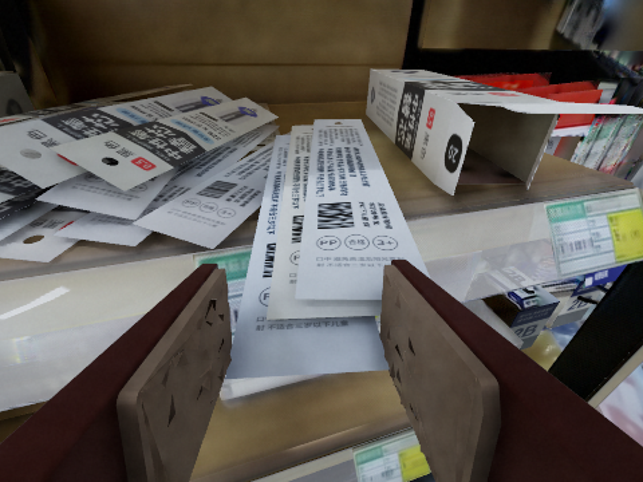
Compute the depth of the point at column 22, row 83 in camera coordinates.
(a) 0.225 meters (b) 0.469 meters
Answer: a
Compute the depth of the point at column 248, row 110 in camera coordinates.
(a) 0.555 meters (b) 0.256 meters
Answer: b
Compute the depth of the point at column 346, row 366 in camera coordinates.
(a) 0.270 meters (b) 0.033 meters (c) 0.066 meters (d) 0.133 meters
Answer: c
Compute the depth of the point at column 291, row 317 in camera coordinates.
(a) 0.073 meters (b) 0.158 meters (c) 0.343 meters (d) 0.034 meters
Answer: a
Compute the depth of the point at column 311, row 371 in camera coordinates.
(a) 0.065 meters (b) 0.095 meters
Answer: a
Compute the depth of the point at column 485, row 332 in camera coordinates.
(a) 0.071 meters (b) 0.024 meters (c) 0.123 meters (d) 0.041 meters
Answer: d
